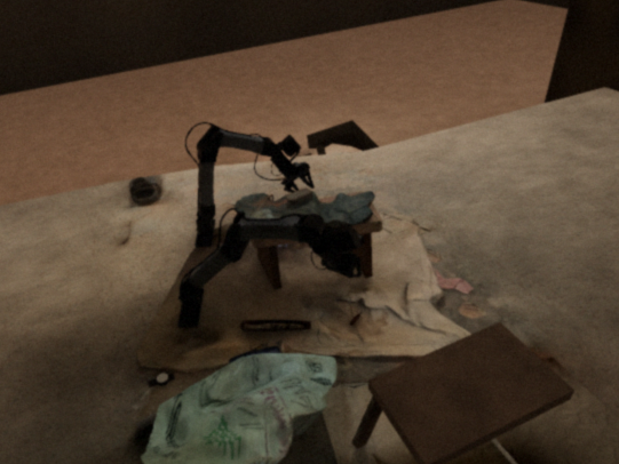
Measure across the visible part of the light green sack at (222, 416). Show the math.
True span ≈ 45.8 cm
Opposite edges: (153, 426), (326, 403)
Span in the image = √((326 − 153)² + (426 − 403)²) = 175 px
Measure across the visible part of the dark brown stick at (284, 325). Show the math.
True span ≈ 22.8 cm
Opposite edges: (240, 325), (311, 325)
Span in the image = 311 − 240 = 71 px
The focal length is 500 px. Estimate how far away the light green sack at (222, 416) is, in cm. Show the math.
Depth = focal length × true span / span in the image = 500 × 45.8 / 175 = 130.9 cm
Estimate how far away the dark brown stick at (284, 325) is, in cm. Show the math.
Depth = focal length × true span / span in the image = 500 × 22.8 / 71 = 160.6 cm
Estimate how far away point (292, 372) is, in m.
1.347
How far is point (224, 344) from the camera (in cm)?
158.0
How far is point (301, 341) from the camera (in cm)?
157.8
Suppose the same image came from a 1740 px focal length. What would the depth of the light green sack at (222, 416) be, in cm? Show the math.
Depth = focal length × true span / span in the image = 1740 × 45.8 / 175 = 455.4 cm
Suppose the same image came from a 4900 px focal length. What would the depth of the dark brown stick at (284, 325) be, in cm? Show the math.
Depth = focal length × true span / span in the image = 4900 × 22.8 / 71 = 1573.5 cm
